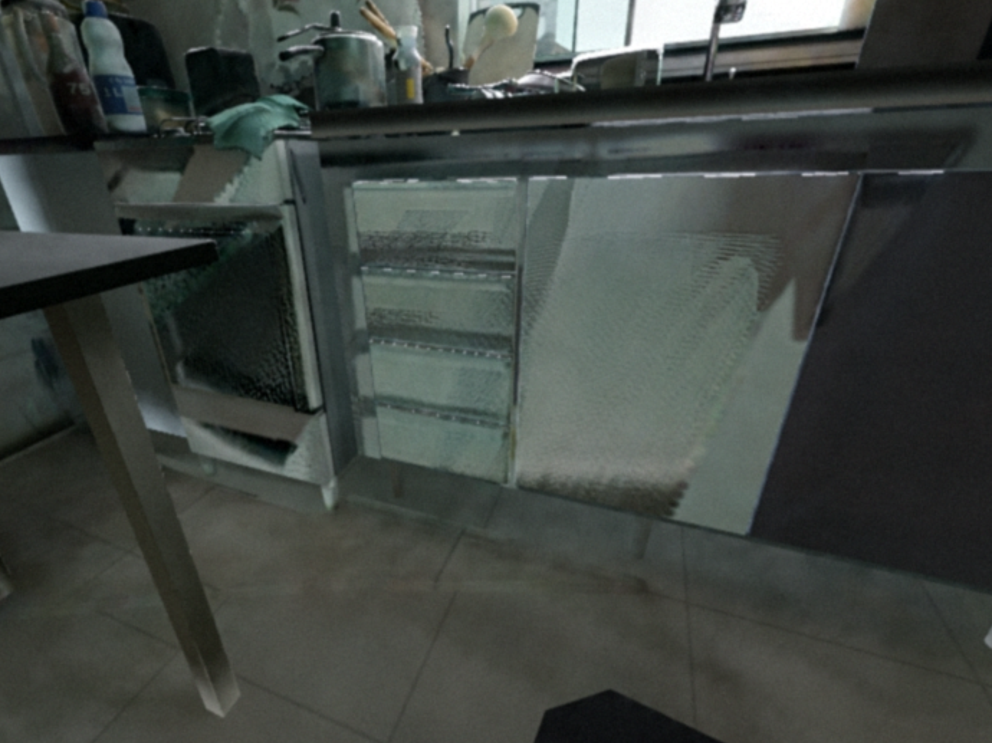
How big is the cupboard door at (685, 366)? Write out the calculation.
Actual size ≈ 60.5 cm
Edge pixels: (679, 520), (693, 175)
Apparent size = √((693 - 679)² + (520 - 175)²) = 345 px
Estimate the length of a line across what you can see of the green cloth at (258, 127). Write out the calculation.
Actual size ≈ 18.8 cm
Edge pixels: (214, 148), (304, 106)
Apparent size = √((304 - 214)² + (148 - 106)²) = 99 px
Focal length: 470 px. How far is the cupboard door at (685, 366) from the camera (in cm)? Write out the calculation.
Distance = focal length × actual size / apparent size = 470 × 60.5 / 345 = 82.4 cm
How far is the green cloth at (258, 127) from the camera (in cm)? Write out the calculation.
Distance = focal length × actual size / apparent size = 470 × 18.8 / 99 = 89.3 cm
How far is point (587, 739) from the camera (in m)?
0.525
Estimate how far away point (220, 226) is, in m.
0.969
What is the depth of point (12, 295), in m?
0.396
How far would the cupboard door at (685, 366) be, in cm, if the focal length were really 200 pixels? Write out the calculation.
Distance = focal length × actual size / apparent size = 200 × 60.5 / 345 = 35.1 cm
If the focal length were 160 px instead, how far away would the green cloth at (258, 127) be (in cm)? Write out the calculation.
Distance = focal length × actual size / apparent size = 160 × 18.8 / 99 = 30.4 cm
